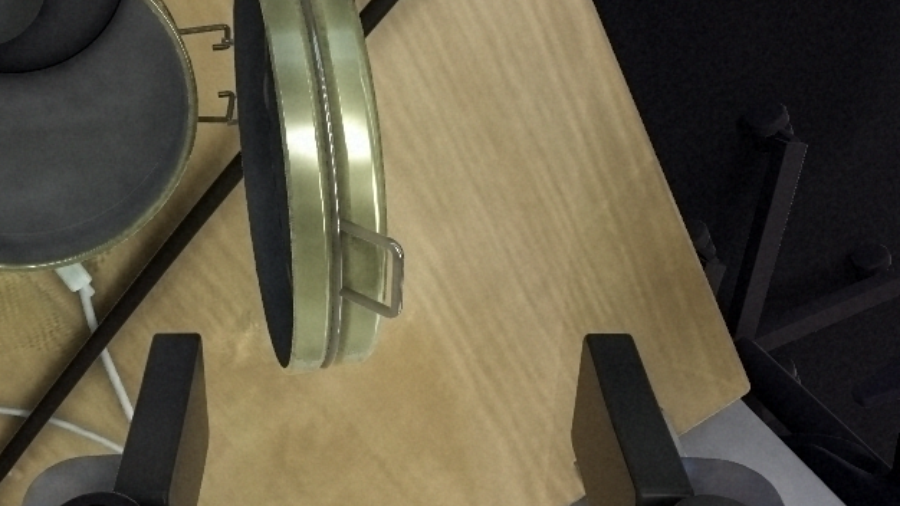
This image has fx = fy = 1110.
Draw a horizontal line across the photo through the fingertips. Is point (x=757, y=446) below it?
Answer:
Yes.
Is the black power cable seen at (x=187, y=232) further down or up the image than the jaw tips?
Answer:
Up.
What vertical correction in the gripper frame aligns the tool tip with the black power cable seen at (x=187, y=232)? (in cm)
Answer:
11.4 cm down.
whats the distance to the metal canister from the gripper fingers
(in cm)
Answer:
Around 20.2 cm.
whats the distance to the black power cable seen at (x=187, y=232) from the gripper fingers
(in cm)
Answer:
Around 29.2 cm.
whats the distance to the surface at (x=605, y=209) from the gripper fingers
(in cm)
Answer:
Around 38.0 cm.
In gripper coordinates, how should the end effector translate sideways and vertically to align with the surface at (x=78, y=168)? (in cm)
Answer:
9.0 cm left; 4.2 cm down.
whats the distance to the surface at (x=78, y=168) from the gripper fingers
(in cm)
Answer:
Around 19.4 cm.
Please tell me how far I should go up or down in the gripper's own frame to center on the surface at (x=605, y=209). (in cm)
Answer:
14.0 cm down.
